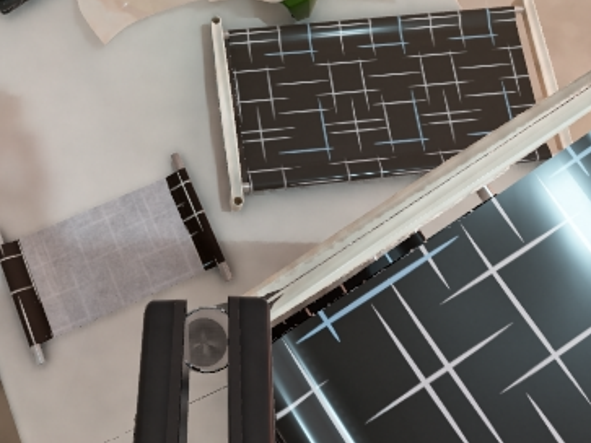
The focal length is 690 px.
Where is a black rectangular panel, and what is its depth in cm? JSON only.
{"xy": [376, 96], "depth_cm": 92.6}
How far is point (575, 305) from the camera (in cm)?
30.9
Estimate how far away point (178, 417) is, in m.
0.101
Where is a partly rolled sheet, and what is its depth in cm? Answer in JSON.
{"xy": [132, 258], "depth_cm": 88.0}
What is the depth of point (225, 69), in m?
0.918
